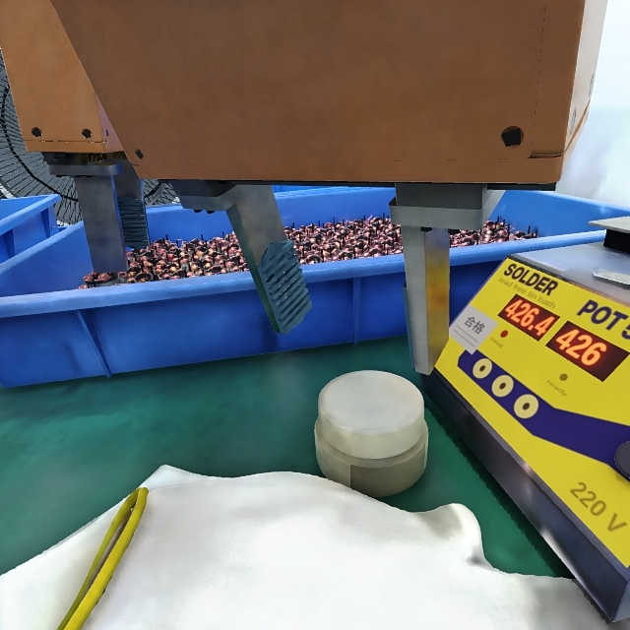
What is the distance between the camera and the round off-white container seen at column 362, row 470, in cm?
About 18.5 cm
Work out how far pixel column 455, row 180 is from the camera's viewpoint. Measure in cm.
About 9.9 cm
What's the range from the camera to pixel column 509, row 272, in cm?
About 22.5 cm
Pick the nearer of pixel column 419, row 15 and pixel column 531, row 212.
Pixel column 419, row 15
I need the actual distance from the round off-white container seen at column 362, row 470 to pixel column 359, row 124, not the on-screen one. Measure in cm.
About 14.4 cm
